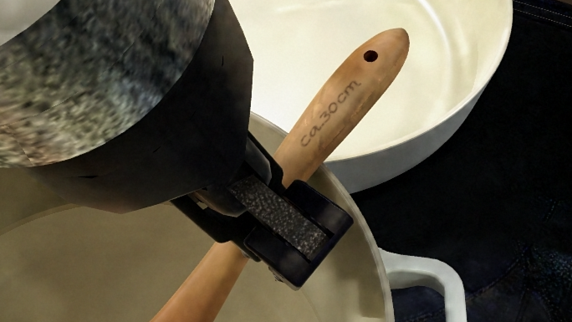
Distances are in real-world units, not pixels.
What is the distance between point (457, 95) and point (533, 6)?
0.120 metres

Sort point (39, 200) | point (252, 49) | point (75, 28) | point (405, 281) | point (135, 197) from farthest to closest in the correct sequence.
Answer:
point (252, 49) → point (39, 200) → point (405, 281) → point (135, 197) → point (75, 28)

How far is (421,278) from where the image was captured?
1.155ft

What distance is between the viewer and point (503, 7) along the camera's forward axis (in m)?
0.525

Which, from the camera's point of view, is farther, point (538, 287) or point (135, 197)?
point (538, 287)

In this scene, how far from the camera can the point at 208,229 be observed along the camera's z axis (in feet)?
0.933

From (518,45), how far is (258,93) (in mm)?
191

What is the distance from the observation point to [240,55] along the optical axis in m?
0.229

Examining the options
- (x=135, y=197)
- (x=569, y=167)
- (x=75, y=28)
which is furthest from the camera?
(x=569, y=167)

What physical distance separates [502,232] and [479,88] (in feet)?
0.287

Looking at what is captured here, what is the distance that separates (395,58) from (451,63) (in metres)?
0.203

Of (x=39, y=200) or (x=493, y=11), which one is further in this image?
(x=493, y=11)

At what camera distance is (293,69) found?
55.6cm

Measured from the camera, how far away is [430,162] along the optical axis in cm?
52.5

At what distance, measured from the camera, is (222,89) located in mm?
216

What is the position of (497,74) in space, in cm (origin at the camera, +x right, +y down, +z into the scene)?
(14.3, -5.8, 57.6)

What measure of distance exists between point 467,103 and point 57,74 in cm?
34.2

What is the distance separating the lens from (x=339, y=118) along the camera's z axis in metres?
0.364

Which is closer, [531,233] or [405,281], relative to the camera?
[405,281]

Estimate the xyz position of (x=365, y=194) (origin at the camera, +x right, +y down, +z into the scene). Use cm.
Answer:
(4.8, 2.0, 50.7)

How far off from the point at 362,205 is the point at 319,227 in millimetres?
248

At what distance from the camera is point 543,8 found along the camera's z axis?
61.0cm

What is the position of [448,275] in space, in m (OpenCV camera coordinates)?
(0.067, 0.047, 0.346)
